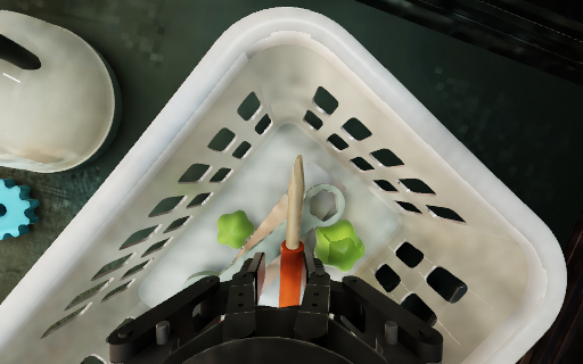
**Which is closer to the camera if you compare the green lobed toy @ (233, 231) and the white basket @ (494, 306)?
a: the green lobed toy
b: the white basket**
b

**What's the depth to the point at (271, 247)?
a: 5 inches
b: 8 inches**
b

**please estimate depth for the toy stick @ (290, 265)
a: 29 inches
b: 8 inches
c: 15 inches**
b

